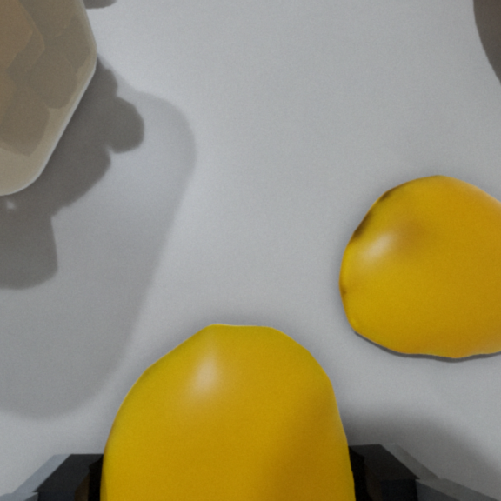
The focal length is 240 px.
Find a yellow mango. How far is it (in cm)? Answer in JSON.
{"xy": [433, 283], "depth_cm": 8.5}
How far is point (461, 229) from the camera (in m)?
0.089
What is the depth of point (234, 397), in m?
0.065
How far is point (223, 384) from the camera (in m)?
0.067
